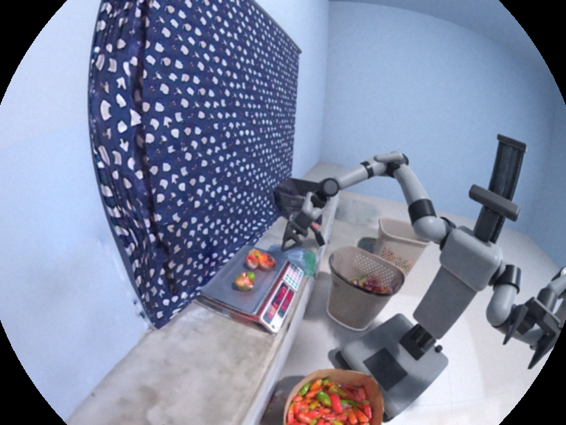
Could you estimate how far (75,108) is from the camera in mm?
251

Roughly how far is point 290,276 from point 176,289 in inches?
18.21

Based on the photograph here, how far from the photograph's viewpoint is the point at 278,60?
108.4 centimetres

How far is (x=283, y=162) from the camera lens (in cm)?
159.4

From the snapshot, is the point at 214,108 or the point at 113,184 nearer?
the point at 113,184

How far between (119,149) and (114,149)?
0.014 m

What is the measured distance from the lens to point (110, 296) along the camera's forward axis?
42.1 centimetres

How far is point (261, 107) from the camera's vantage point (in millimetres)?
1046

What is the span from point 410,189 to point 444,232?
17.8 centimetres

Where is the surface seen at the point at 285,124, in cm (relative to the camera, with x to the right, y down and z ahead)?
(1.9, -65.9, 146.6)

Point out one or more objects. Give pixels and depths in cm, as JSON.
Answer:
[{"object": "plastic basket", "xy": [346, 261], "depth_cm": 128.8}]

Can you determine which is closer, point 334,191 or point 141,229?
point 141,229

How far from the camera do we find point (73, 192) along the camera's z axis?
301mm

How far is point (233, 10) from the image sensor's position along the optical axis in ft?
1.861

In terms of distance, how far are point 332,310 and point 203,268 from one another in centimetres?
82.4

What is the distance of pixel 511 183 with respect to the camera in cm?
34.9

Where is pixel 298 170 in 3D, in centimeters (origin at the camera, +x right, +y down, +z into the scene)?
(16.2, -45.5, 220.4)

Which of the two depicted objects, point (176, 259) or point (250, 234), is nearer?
point (176, 259)
